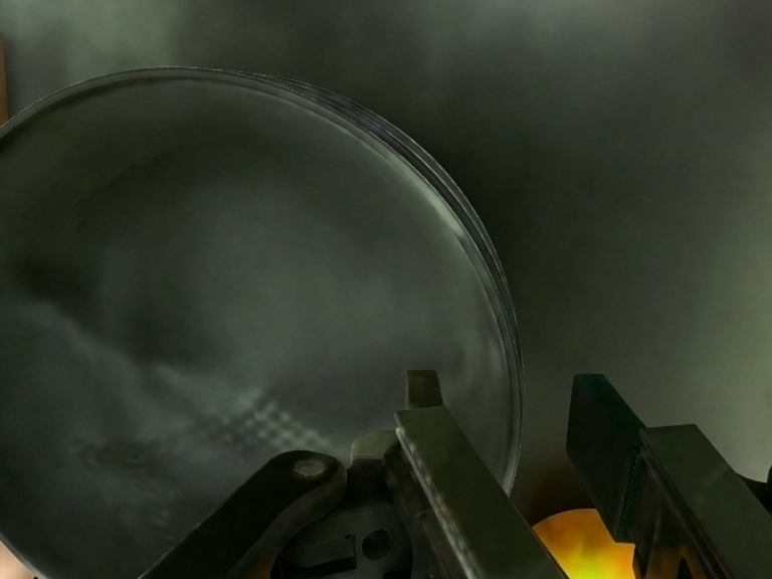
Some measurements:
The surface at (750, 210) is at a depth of 0.23 meters.
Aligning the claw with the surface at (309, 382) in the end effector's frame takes 0.05 meters left and 0.02 meters down.
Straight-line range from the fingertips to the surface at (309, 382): 0.09 meters.
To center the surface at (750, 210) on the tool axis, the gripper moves 0.09 meters right and 0.04 meters up.
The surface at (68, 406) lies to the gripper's left.
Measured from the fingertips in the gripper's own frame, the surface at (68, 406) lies 0.13 meters left, 0.03 meters down and 0.07 meters forward.
